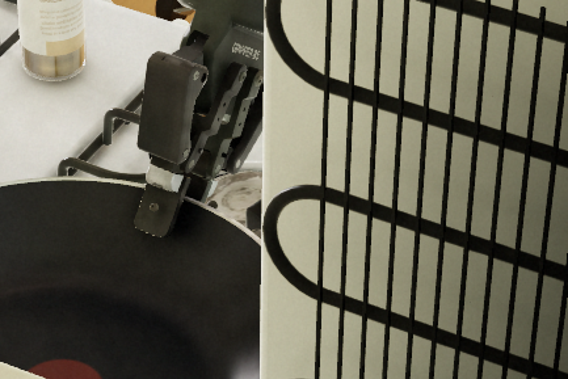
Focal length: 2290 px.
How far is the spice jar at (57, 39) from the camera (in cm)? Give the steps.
Real span ≈ 4.3 cm
Edges: (19, 41), (85, 39)
Apparent span = √((85 − 19)² + (41 − 39)²) = 66 px
Distance = focal length × real span ÷ apparent span = 2290 × 4.3 ÷ 66 = 149.2 cm
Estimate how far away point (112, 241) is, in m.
1.313
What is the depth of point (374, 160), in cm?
77.1
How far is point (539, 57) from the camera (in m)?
0.710
